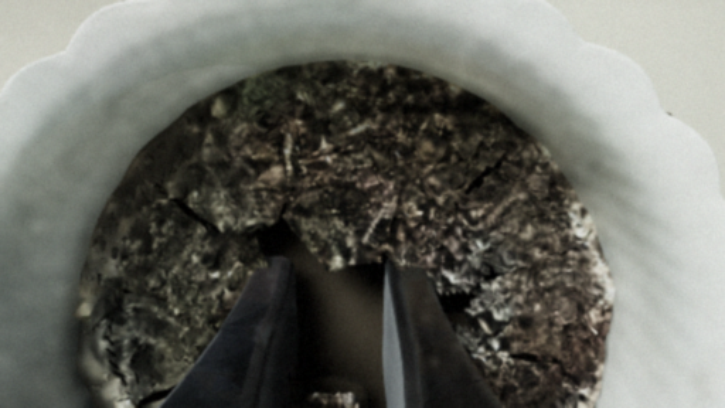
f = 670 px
Input: In the left-right direction, how far is the point at <674, 67> from the fingers? [cm]
Output: right: 8.3
Input: how much distance between gripper fingers and the dark brown soil @ <241, 102>
[cm] Just the number.
Output: 4.3
Input: What's the distance from my viewpoint to the point at <57, 16>? [cm] Just the number.
Output: 16.9
Input: How far into the scene is the point at <367, 115>, counting from the camera? [cm] Just the number.
Output: 11.9
Input: The point at <674, 67>: still ahead of the fingertips after they advance 3 cm in the direction they face?
Output: yes
